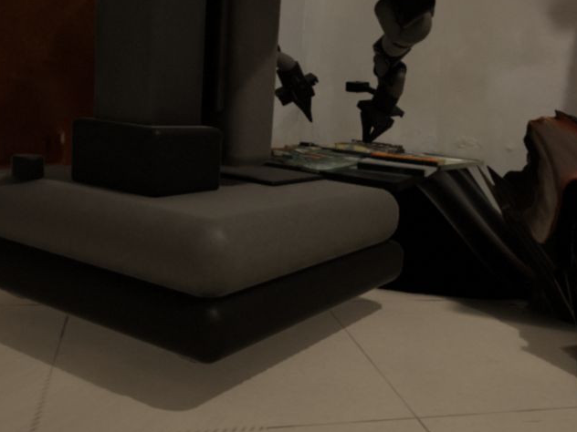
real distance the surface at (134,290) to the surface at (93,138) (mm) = 225
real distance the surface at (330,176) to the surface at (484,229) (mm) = 333
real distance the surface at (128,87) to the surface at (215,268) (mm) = 284
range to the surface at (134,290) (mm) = 737
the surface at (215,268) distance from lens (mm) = 681
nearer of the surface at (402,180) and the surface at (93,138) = surface at (93,138)
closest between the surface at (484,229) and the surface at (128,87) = surface at (128,87)
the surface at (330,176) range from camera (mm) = 1128
